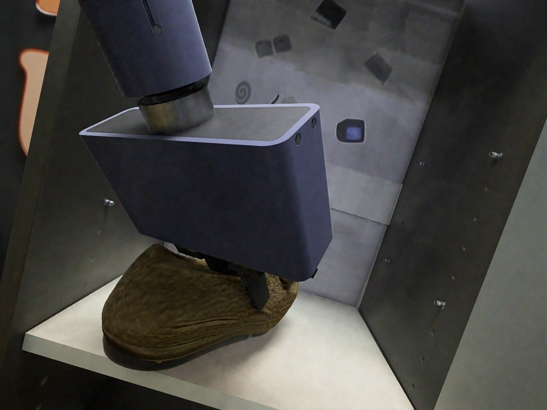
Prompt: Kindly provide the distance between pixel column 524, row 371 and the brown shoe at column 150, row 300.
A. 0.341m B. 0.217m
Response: B.

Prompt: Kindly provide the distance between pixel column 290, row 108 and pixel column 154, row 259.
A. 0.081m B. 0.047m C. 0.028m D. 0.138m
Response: D.

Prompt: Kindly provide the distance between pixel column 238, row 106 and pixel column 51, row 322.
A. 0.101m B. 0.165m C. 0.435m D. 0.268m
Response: D.

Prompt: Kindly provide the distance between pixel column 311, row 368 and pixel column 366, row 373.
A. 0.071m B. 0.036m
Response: A.

